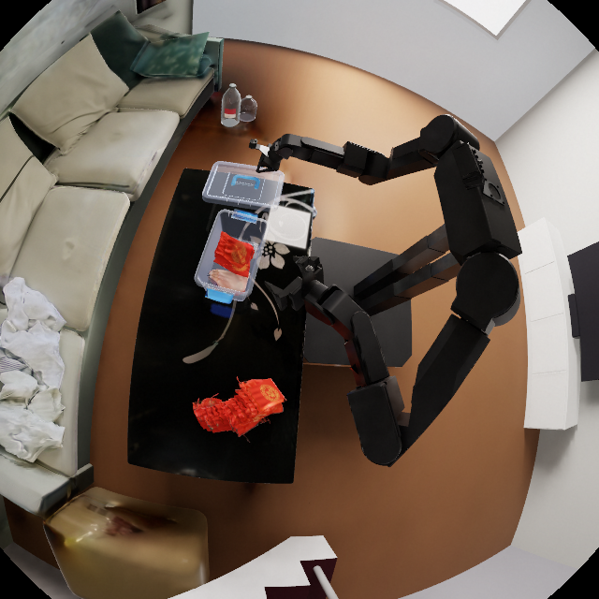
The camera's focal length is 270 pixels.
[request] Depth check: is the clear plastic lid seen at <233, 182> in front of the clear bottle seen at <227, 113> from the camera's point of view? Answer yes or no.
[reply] yes
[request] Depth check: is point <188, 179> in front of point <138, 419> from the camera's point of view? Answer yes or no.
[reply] no
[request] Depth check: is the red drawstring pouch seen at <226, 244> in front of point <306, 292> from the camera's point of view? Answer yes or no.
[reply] no
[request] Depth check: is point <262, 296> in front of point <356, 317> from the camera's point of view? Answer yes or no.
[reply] no
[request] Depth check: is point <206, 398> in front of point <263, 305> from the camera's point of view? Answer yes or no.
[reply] yes
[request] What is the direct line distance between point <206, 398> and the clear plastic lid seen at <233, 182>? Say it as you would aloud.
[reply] seventy-six centimetres
